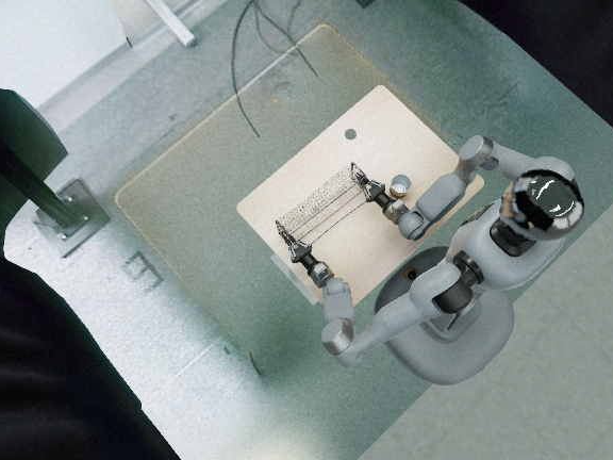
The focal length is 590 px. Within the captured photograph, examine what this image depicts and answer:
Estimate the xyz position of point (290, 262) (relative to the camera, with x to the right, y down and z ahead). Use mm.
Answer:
(-62, 123, 2237)

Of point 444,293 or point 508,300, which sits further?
point 508,300

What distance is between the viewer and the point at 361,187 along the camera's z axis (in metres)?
2.289

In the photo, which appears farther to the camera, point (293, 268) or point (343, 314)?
point (293, 268)

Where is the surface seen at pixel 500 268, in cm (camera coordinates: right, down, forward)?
(50.1, 10.0, 152.4)

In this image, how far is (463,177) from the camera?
1.985 meters

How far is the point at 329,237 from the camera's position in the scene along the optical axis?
2261 millimetres

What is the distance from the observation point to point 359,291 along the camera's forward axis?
86.84 inches

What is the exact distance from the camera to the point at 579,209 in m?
1.281

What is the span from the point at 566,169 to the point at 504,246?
0.299m

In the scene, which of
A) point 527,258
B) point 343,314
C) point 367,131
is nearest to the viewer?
point 527,258

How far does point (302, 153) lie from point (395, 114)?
1.355 ft

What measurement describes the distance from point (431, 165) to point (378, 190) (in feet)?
0.968

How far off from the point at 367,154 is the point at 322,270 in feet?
1.941

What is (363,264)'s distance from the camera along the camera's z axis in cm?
223.3

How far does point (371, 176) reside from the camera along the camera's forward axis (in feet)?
7.637

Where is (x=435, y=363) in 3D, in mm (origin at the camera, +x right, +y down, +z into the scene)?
(552, 570, 2520)

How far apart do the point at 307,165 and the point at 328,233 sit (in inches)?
11.49

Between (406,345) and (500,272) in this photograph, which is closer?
(500,272)

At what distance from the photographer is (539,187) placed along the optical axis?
4.219 feet

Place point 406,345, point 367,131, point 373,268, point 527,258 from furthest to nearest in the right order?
point 406,345, point 367,131, point 373,268, point 527,258

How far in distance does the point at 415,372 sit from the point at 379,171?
0.898m

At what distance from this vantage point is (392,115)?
239.7cm
